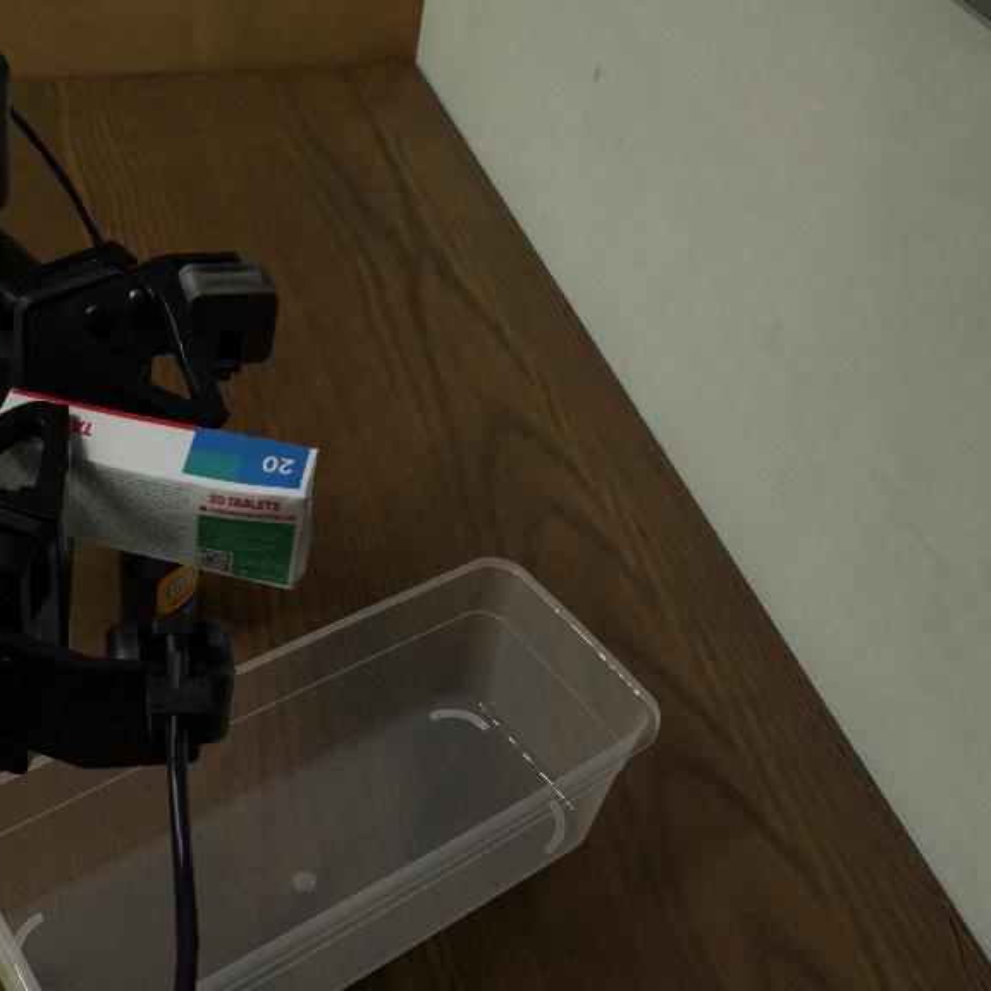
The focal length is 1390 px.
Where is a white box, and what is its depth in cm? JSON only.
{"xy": [214, 518], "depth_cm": 50.5}
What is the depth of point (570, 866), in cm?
71.1
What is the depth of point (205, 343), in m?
0.614
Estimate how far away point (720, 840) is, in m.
0.731
